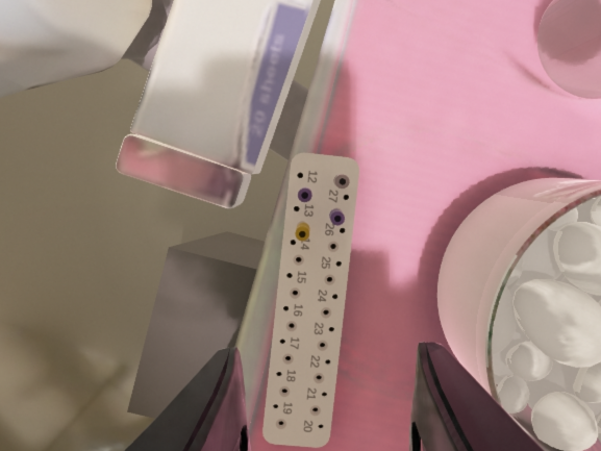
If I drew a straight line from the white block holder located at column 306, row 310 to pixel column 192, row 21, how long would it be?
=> 10.3 cm.
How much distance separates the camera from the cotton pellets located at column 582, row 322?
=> 13.2 cm.
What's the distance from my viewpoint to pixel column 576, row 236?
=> 14.0 cm.
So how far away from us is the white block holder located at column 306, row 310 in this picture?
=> 16.0 cm.
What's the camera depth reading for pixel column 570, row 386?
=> 15.0 cm.
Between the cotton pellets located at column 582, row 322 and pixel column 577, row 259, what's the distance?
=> 1.6 cm.
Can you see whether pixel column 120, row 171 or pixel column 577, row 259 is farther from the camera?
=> Pixel column 120, row 171.
